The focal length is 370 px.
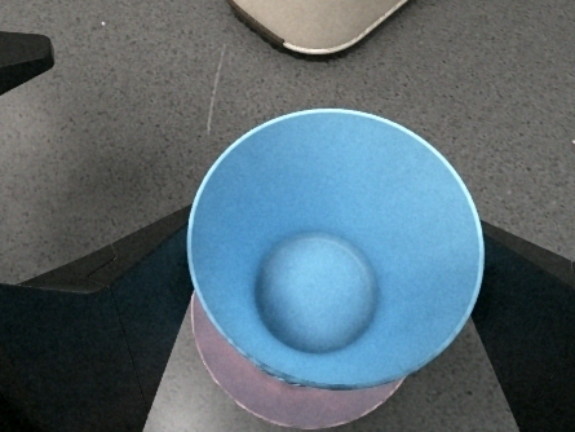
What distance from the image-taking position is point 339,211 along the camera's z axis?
0.501 feet

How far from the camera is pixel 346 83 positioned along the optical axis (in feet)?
1.010

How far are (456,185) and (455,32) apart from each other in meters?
0.292

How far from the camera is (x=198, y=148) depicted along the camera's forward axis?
28.3 centimetres

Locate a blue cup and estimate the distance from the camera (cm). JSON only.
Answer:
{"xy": [345, 281], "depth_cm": 16.5}

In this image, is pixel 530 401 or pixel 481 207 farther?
pixel 481 207

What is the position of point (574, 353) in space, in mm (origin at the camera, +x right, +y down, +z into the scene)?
(53, 26, 66)

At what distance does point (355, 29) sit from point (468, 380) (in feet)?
0.876

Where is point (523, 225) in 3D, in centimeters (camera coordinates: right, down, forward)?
(16.9, 0.8, 26.1)

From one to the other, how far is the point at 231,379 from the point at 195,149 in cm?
17.3

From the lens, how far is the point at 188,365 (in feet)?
0.734

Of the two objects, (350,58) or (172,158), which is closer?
(172,158)

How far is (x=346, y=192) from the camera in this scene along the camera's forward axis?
140 mm

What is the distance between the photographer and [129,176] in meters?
0.274

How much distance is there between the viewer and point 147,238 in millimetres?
83

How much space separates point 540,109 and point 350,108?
15.3 centimetres

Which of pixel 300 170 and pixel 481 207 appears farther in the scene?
pixel 481 207

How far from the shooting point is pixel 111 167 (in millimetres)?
277
